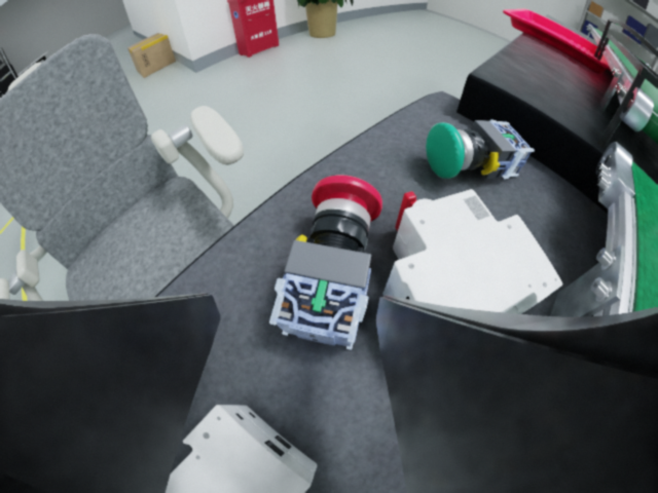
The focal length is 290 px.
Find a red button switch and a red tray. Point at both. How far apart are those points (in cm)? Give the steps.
Red button switch: at (326, 267), depth ≈ 12.3 cm
Red tray: at (569, 45), depth ≈ 29.2 cm
Gap across the image ≈ 57.2 cm
Depth gap = 29.2 − 12.3 = 16.9 cm
Total distance = √(gap across the image² + depth gap²) = √(57.2² + 16.9²) = 59.6 cm
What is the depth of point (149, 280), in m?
0.457
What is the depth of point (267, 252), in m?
0.165
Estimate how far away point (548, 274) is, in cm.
11.1
